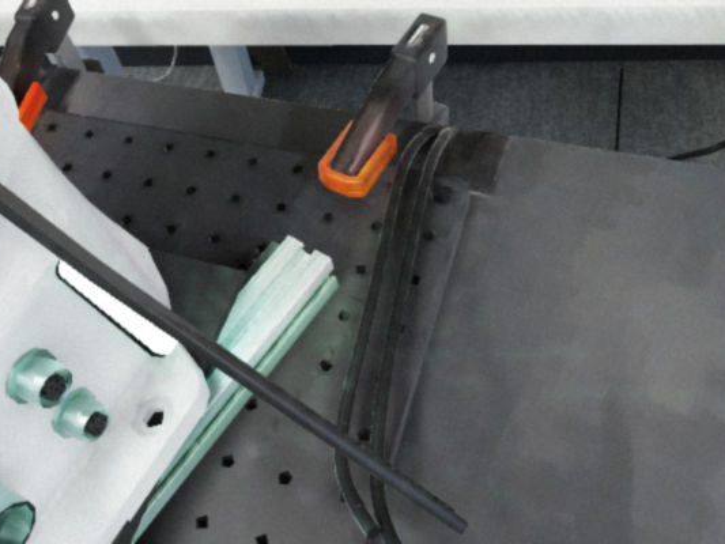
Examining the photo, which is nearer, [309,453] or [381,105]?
[309,453]

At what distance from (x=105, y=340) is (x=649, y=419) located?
0.214 meters

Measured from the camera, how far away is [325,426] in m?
0.199

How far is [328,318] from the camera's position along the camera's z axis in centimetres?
32.6

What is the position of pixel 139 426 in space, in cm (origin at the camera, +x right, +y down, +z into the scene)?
(-8.3, 5.7, 26.8)

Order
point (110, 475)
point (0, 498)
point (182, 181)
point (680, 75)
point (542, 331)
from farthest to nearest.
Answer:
point (680, 75)
point (182, 181)
point (542, 331)
point (110, 475)
point (0, 498)

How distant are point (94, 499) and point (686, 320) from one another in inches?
9.90

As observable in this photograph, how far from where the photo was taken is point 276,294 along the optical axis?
315mm

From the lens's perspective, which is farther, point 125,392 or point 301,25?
point 301,25

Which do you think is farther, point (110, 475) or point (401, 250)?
point (401, 250)

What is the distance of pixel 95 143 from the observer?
1.321 feet

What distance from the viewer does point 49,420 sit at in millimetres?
237

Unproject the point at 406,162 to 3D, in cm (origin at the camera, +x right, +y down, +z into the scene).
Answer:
(2.1, -5.4, 35.7)

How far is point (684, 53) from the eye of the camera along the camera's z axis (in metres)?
1.431

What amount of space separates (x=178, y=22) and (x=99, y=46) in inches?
15.36

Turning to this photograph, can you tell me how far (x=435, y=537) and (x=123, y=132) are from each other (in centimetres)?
27.2

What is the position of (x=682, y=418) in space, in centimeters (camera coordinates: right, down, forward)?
(12.9, 5.9, 29.8)

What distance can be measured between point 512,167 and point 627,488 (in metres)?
0.168

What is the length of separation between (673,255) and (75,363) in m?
0.261

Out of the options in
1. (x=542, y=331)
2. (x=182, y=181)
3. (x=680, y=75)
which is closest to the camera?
(x=542, y=331)

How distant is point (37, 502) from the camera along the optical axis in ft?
0.808

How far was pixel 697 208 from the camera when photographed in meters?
0.351

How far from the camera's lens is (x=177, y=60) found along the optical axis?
156.3 cm
